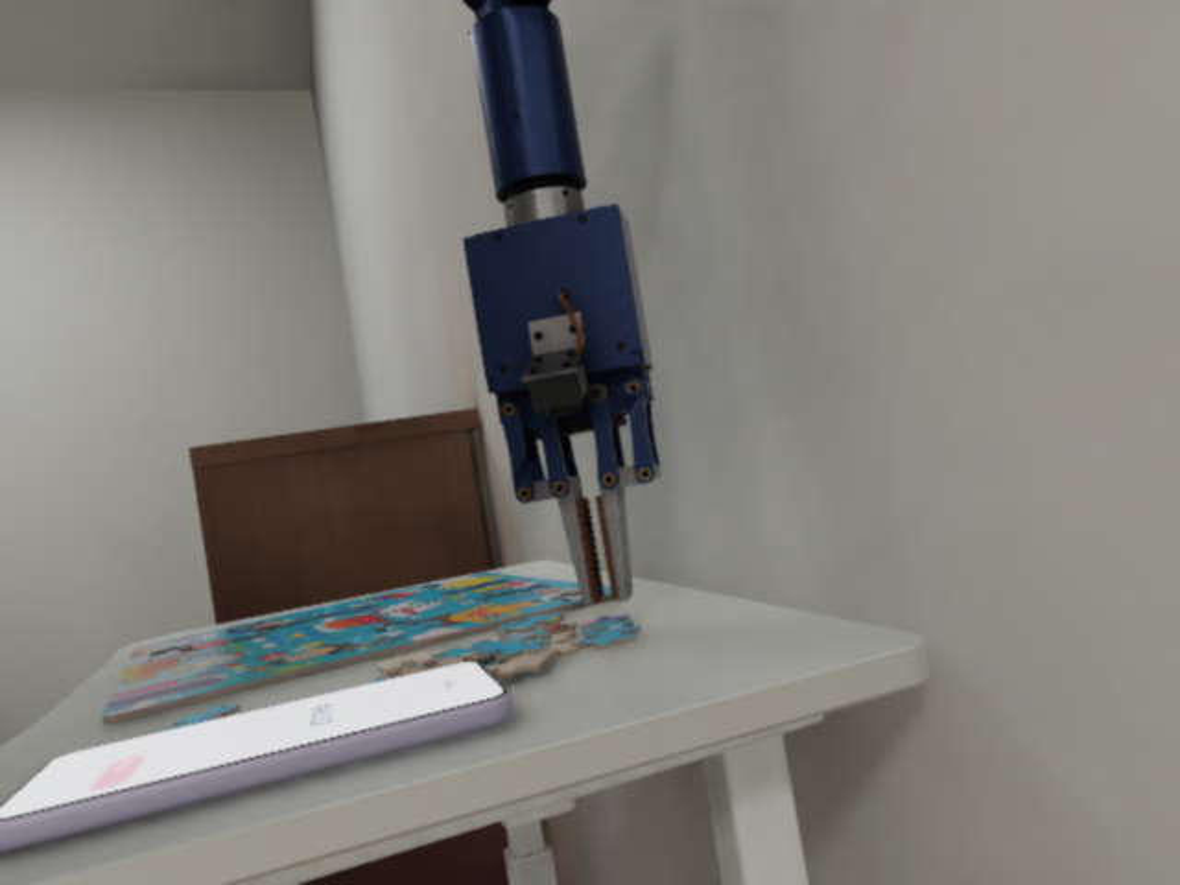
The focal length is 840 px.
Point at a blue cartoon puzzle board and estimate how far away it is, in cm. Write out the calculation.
Pixel: (196, 662)
Opposite edges: (114, 688), (559, 580)
Apparent size = sqrt((559 - 114)^2 + (688 - 580)^2) = 458 px
Actual size ≈ 30.2 cm
Depth = focal length * actual size / apparent size = 840 * 30.2 / 458 = 55.4 cm
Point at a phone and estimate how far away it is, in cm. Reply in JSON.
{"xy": [122, 793], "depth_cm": 26.4}
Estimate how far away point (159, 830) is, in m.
0.25
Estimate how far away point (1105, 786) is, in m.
0.26
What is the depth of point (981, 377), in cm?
28.3
